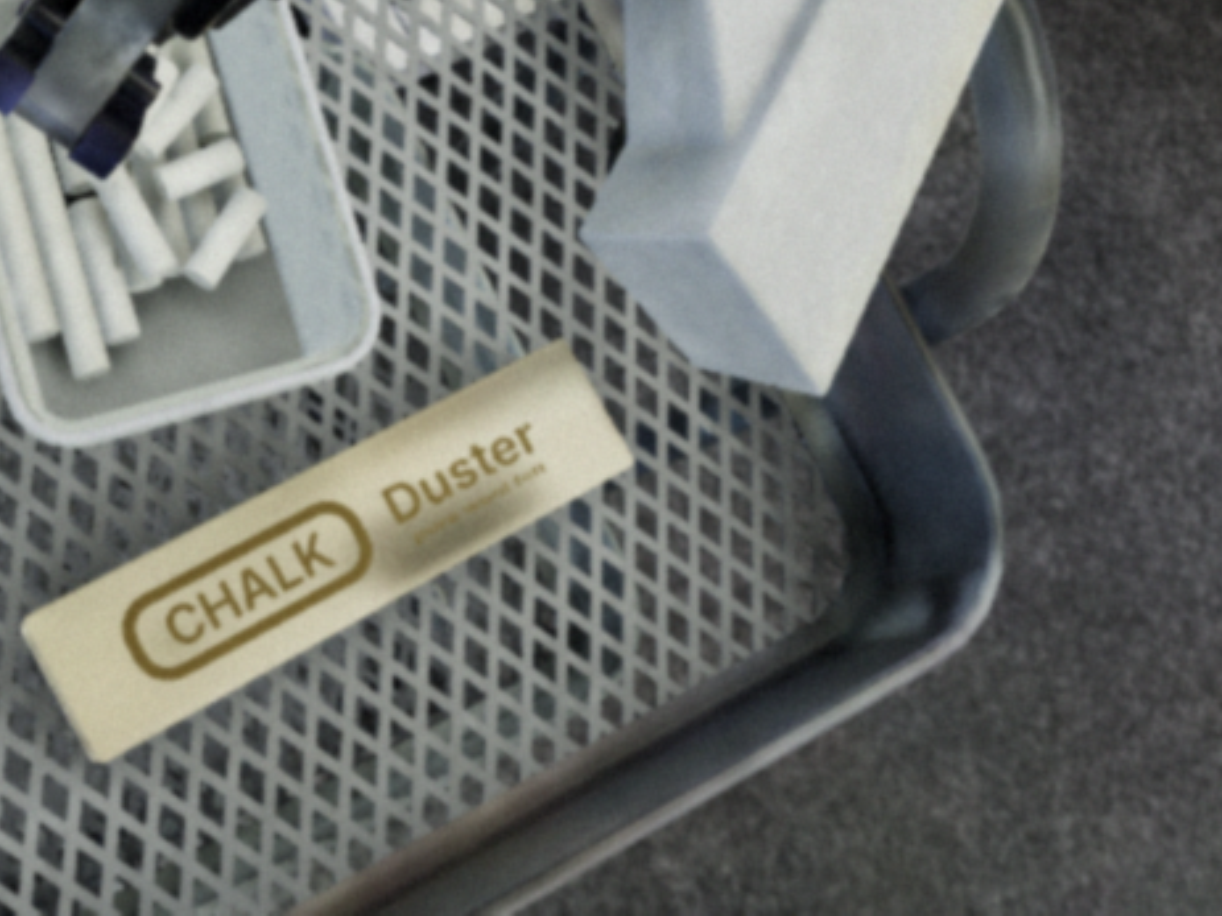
**Question:** Longest visible extent of the board rubber located at x=360, y=547?
**Answer:** 15.0 centimeters

**Question:** Could you tell me the width of the board rubber located at x=360, y=547?
**Answer:** 3.7 centimeters

